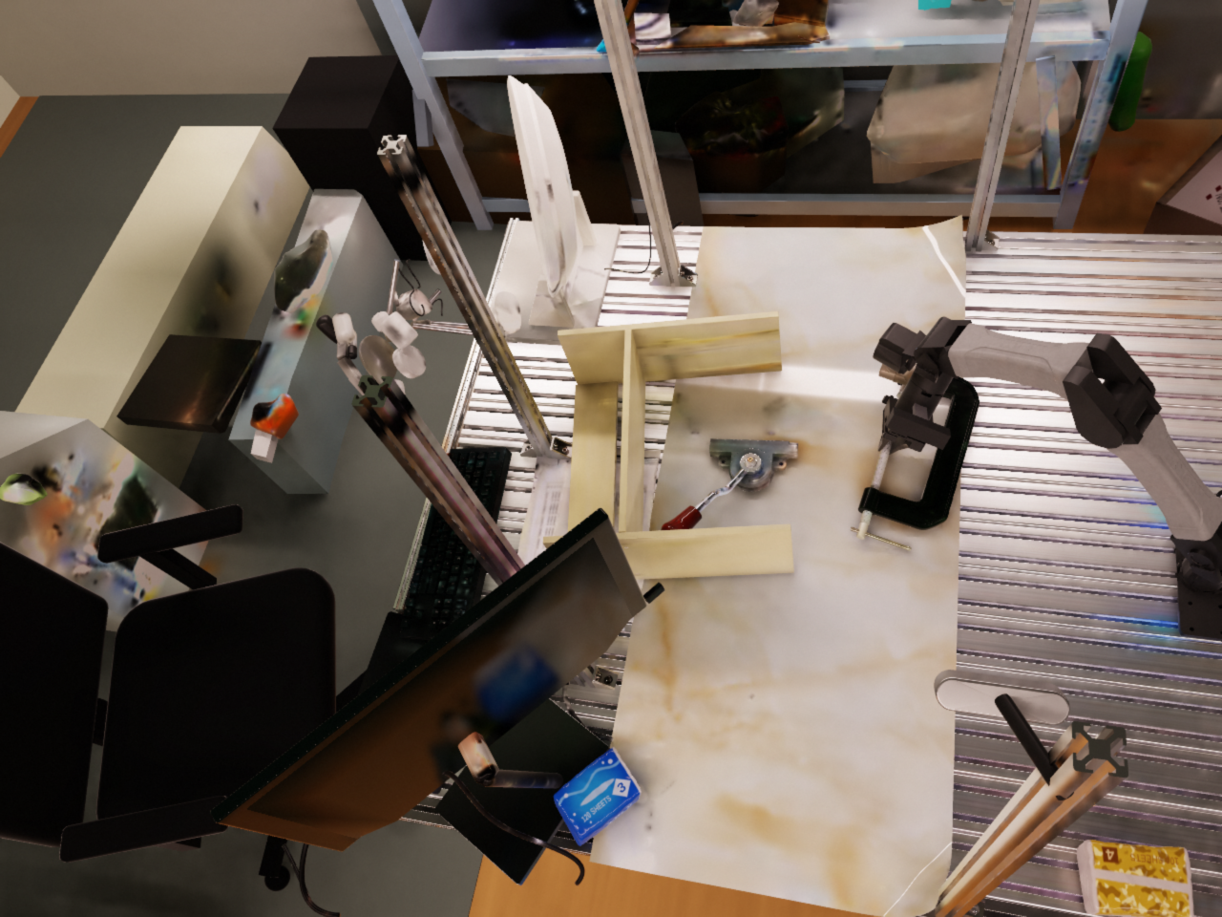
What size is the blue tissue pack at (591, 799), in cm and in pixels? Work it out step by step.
True size: about 11.8 cm
Edge pixels: (564, 821), (629, 770)
Apparent size = sqrt((629 - 564)^2 + (821 - 770)^2) = 83 px
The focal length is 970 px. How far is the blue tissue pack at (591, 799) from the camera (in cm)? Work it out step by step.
Depth = focal length * true size / apparent size = 970 * 11.8 / 83 = 137.9 cm
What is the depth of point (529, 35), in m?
2.522
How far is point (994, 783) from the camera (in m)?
1.379
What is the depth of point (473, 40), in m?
2.556
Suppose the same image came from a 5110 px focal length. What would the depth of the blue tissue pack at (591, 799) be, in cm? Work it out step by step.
Depth = focal length * true size / apparent size = 5110 * 11.8 / 83 = 726.5 cm
